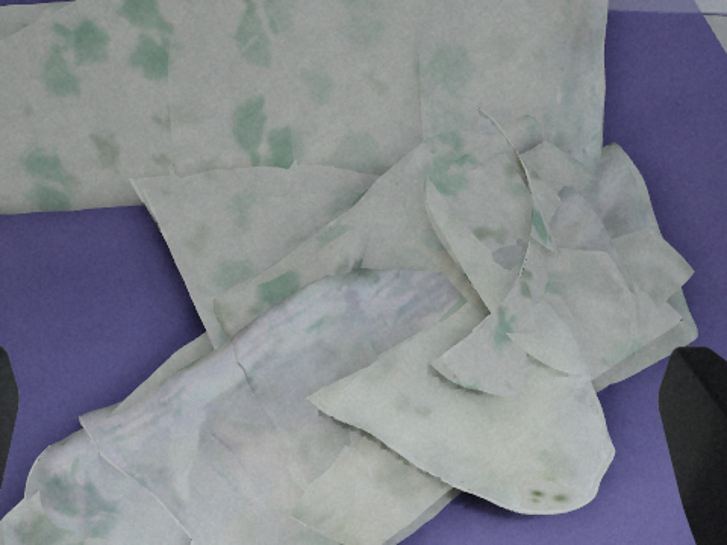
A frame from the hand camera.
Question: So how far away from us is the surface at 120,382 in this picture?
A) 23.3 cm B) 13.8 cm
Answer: A)

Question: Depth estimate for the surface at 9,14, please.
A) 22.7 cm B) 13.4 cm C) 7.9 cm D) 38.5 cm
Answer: A)

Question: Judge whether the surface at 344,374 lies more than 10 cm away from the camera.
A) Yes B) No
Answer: A)

